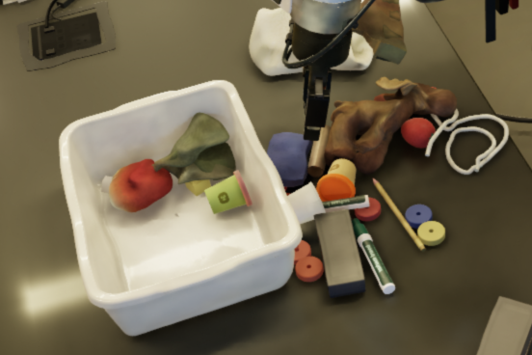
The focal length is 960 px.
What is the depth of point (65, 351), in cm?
123.1
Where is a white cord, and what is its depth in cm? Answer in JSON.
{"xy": [488, 153], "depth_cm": 138.5}
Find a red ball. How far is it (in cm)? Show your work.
Location: (412, 134)
Opposite edges: (409, 144), (424, 118)
Apparent span = sqrt((424 - 409)**2 + (144 - 118)**2) = 30 px
Real span ~ 4.3 cm
Depth = focal length * real span / apparent span = 960 * 4.3 / 30 = 137.6 cm
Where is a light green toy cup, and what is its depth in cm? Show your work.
Location: (231, 192)
Opposite edges: (209, 202), (240, 189)
Apparent span = sqrt((240 - 209)**2 + (202 - 189)**2) = 34 px
Real span ~ 4.8 cm
Depth = focal length * real span / apparent span = 960 * 4.8 / 34 = 135.5 cm
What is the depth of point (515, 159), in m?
1.381
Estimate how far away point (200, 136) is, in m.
1.399
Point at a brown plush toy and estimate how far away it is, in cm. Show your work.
Location: (359, 115)
Opposite edges: (324, 159), (424, 84)
Apparent span = sqrt((424 - 324)**2 + (159 - 84)**2) = 125 px
Real span ~ 19.4 cm
Depth = focal length * real span / apparent span = 960 * 19.4 / 125 = 149.0 cm
